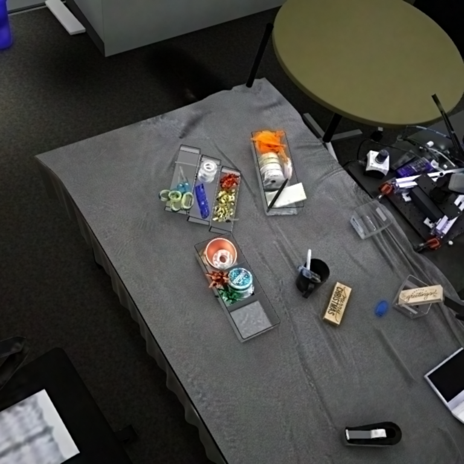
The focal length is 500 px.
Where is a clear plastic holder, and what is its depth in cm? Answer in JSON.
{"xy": [383, 219], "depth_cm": 172.8}
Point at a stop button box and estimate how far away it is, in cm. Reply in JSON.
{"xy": [373, 167], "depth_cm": 183.9}
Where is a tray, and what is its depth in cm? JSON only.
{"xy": [245, 324], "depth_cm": 150.6}
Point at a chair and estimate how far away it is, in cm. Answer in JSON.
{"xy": [80, 417], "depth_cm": 155.2}
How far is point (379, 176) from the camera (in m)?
1.879
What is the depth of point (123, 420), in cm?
199.8
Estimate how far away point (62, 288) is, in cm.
222.5
